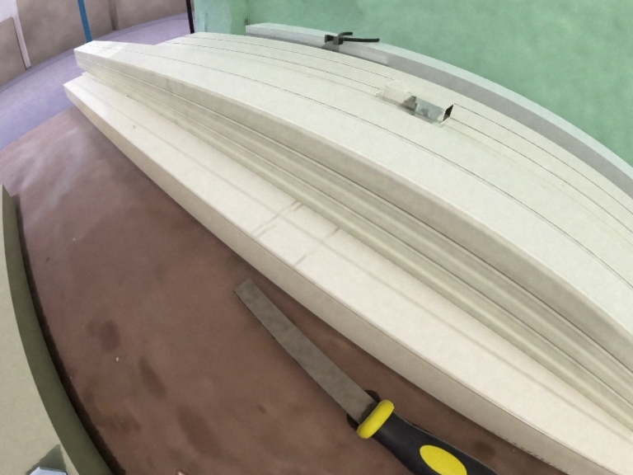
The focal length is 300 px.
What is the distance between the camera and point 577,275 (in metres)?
0.11

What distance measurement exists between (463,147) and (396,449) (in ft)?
0.61

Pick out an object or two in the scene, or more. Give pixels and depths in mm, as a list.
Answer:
- metal file (433, 460): 119 mm

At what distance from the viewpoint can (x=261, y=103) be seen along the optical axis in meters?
0.20

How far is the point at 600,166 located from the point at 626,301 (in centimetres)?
51.5

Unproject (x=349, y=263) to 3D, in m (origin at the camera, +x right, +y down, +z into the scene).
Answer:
(0.021, 0.016, 0.185)

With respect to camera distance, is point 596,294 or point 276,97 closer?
point 596,294

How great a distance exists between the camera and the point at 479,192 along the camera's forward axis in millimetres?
141

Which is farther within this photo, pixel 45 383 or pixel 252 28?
pixel 252 28

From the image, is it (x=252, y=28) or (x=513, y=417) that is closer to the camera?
(x=513, y=417)

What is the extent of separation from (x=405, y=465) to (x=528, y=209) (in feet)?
0.51

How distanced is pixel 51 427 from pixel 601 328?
0.30m

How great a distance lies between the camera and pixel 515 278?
126mm

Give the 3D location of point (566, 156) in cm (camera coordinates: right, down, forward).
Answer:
(38.9, -12.6, 33.7)

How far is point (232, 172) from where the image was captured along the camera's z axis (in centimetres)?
24.1

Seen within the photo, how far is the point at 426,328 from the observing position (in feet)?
0.52

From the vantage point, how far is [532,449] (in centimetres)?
12.4

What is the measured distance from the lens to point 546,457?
11.8cm
